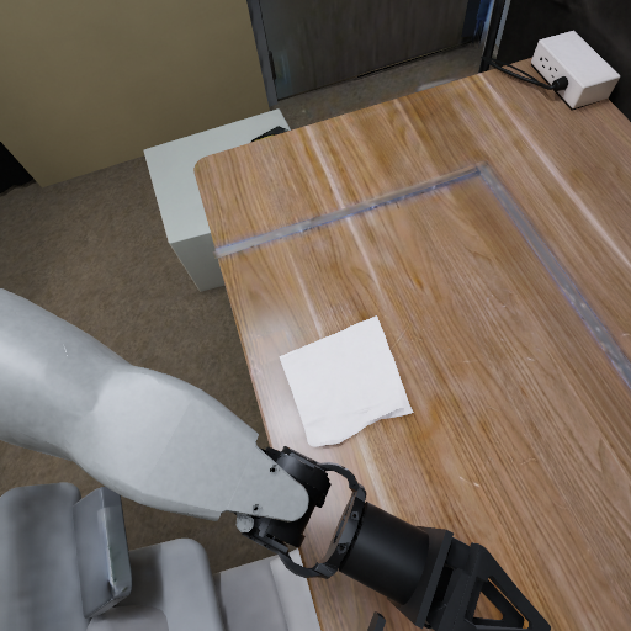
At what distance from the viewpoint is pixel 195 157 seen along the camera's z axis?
1.610m

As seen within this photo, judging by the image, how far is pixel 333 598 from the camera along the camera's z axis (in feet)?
1.671

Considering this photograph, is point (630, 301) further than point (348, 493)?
Yes

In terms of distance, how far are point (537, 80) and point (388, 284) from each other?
0.515m

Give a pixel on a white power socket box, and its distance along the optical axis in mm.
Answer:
(592, 77), 769 mm

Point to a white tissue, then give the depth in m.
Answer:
[324, 390], 0.609 m

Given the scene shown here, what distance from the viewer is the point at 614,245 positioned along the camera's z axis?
26.62 inches

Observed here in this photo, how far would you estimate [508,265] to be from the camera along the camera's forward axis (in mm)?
677

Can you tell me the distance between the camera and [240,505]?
33.4 centimetres

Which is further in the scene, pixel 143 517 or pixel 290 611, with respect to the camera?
pixel 143 517

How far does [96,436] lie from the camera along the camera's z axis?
33.1 centimetres

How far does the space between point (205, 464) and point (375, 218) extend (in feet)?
1.675

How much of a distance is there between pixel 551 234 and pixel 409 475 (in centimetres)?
42.1

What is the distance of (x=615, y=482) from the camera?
53.6 centimetres

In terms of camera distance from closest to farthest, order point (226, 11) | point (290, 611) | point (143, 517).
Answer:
point (290, 611) → point (143, 517) → point (226, 11)

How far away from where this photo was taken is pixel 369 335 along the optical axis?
2.098 feet

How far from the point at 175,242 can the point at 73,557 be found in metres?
1.029

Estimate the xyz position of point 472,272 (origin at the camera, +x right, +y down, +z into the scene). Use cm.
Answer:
(23.2, -6.3, 67.7)

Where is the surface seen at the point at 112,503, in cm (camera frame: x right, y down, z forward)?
(-26.2, 24.3, 59.3)
